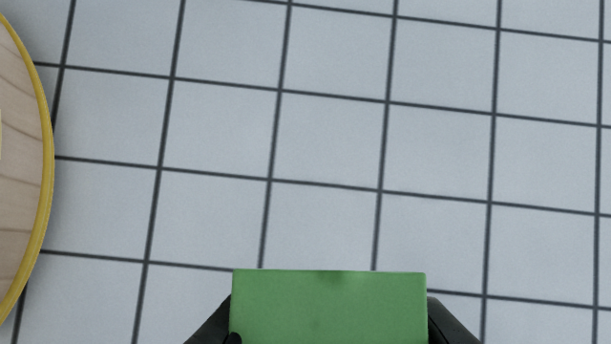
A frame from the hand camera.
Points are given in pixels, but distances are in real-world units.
### How long would a straight line from point (293, 300) to point (250, 324) be?
Approx. 8 mm.

### Report the depth value at point (293, 300).
Approx. 95 mm.

### Is point (5, 139) farther from the camera than point (42, 110)? True or false?
False.

### How far away does point (29, 74) sit from the point where this was shot?
Approx. 222 mm.

### How far is point (250, 324) from where the picture was taken?
Approx. 94 mm.

### What's the distance from my viewpoint to point (360, 321)?
Approx. 94 mm.

### Point (20, 288) is how far from the camera?
Approx. 215 mm.

### How far from point (29, 74) is point (5, 139)?
Approx. 46 mm.

